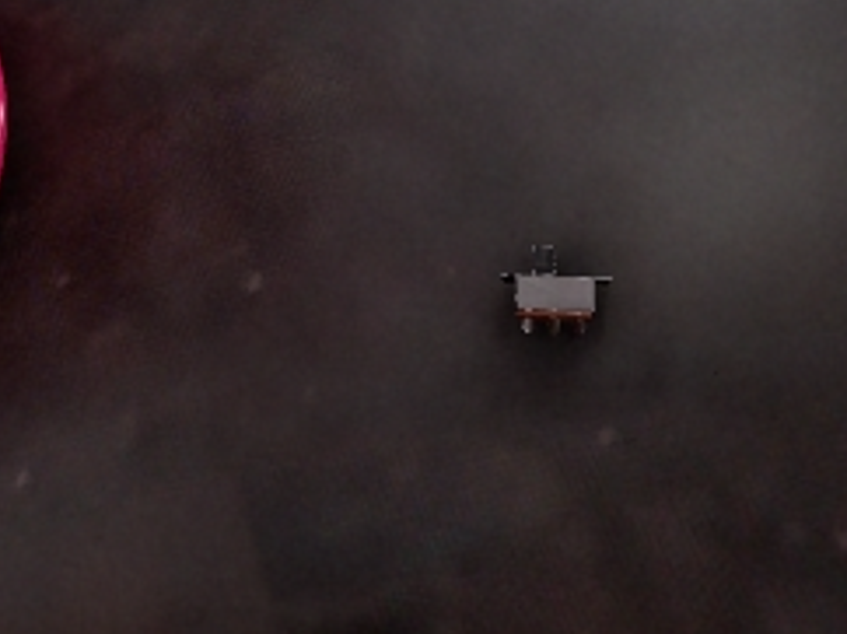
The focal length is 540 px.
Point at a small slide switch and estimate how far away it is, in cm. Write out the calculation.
Position in the image: (558, 302)
Edges: (516, 276), (591, 316)
Apparent span = sqrt((591 - 516)^2 + (316 - 276)^2) = 85 px
Physical span: about 1.2 cm
Depth = focal length * physical span / apparent span = 540 * 1.2 / 85 = 7.6 cm
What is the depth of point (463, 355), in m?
0.085
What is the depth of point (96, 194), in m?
0.102
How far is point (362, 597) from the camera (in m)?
0.082
